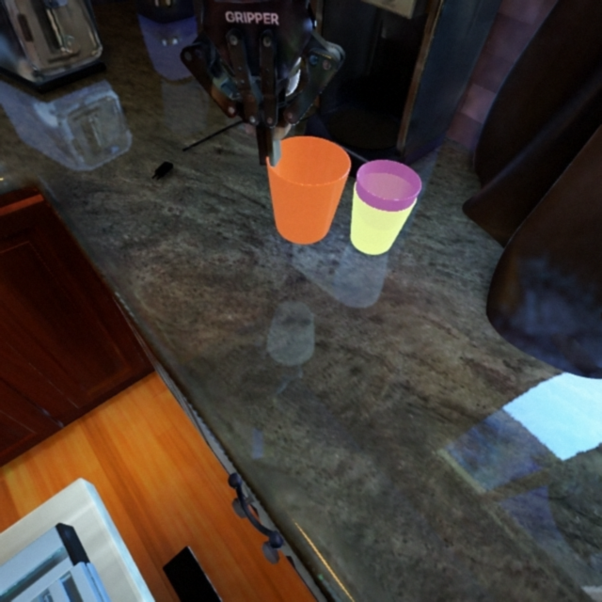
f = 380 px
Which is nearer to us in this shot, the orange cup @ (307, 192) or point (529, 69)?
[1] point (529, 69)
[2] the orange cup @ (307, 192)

2

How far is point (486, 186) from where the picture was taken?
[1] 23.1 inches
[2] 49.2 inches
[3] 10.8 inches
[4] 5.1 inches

1

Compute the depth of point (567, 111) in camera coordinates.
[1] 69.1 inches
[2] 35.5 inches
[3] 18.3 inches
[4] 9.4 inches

3

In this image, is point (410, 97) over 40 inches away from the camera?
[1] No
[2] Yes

1

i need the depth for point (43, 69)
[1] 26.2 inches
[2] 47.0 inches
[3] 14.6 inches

1

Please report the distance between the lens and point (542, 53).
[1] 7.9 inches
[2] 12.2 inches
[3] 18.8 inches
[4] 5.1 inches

3

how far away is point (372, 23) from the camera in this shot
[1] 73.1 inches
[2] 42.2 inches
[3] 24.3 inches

3

